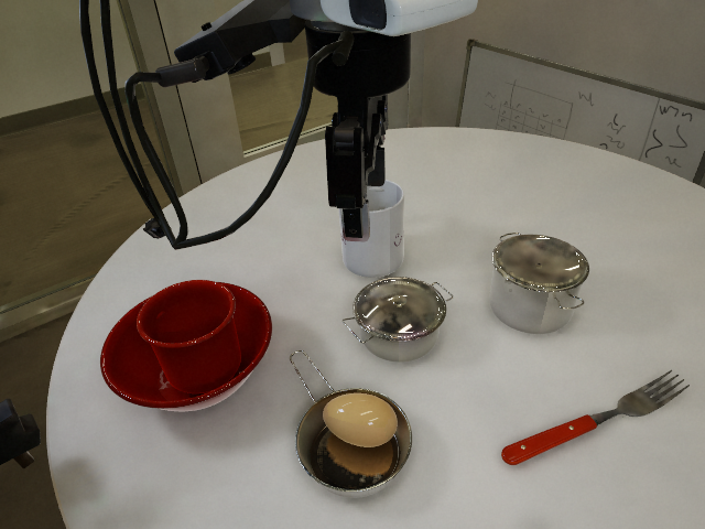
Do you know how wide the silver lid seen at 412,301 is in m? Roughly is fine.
0.09

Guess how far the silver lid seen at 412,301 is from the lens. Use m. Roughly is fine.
0.54

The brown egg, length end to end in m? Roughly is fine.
0.06

